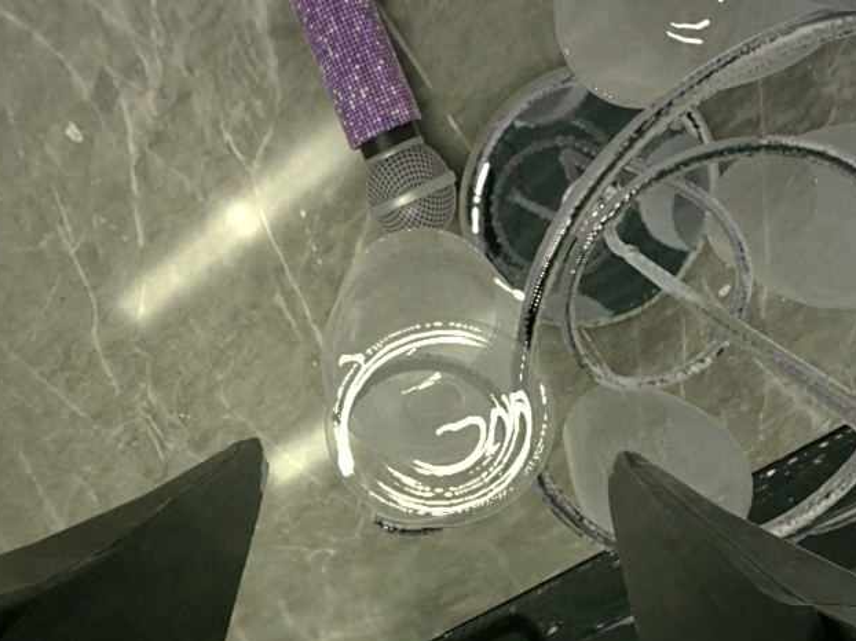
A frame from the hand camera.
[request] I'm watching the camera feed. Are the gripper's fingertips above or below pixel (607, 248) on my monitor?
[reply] Below
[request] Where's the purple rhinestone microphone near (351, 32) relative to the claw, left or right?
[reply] Left
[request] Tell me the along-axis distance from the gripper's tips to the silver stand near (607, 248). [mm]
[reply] About 200 mm
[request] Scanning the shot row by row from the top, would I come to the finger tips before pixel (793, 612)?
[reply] Yes
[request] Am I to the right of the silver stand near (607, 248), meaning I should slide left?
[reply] No
